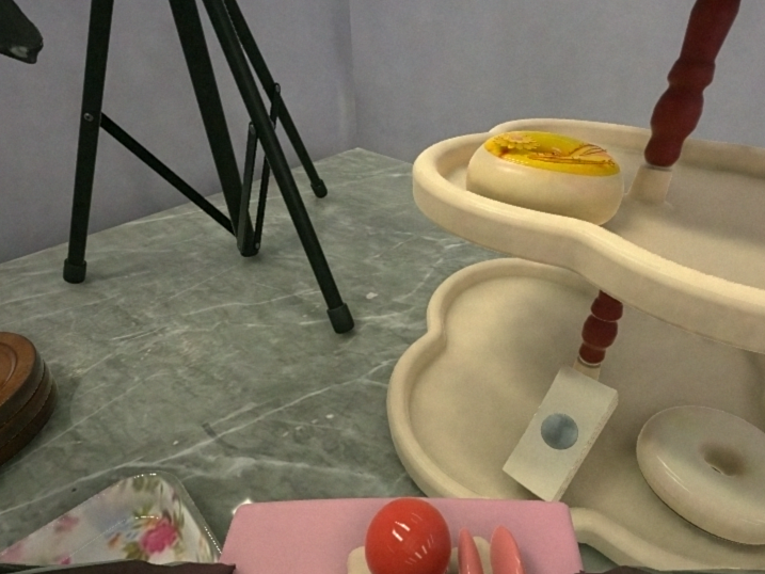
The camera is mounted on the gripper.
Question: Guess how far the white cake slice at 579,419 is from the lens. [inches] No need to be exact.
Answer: roughly 9 in

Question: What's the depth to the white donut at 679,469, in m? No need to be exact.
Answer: roughly 0.22 m

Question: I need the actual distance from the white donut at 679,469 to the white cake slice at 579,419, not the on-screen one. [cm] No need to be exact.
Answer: roughly 6 cm

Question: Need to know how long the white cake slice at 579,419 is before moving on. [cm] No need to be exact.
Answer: roughly 6 cm

